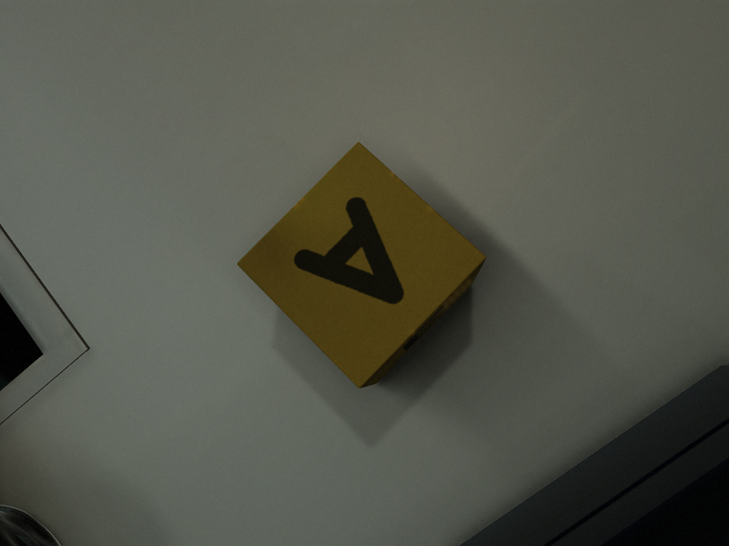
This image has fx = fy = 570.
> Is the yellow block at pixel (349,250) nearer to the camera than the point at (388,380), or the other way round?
yellow block at pixel (349,250)
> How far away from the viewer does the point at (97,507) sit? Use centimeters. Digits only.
20.3
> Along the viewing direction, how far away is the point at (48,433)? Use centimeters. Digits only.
20.9
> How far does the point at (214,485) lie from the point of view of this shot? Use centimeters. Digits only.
20.0
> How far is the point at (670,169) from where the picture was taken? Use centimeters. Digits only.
20.1
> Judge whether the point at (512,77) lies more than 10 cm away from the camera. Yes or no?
yes
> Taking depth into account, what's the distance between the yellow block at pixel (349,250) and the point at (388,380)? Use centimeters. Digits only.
6.2
